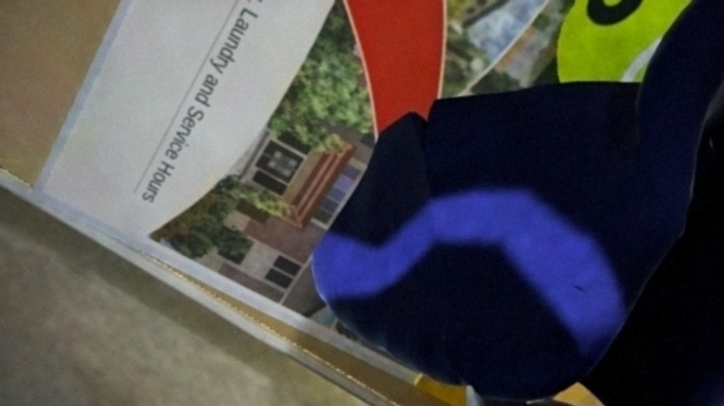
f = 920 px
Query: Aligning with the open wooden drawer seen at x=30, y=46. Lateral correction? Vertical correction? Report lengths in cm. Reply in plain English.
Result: 17.1 cm to the left and 4.8 cm up should do it.
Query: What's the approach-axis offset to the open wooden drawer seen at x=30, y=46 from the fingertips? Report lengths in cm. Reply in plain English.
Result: Roughly 20.2 cm ahead of the tips.
